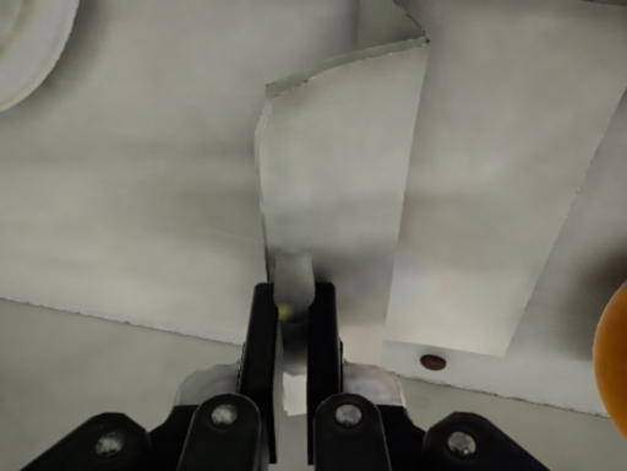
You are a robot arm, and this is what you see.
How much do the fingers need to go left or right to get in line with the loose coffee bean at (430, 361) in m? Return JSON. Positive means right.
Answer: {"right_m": 0.051}
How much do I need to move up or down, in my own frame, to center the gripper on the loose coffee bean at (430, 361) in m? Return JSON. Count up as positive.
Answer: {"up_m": -0.063}
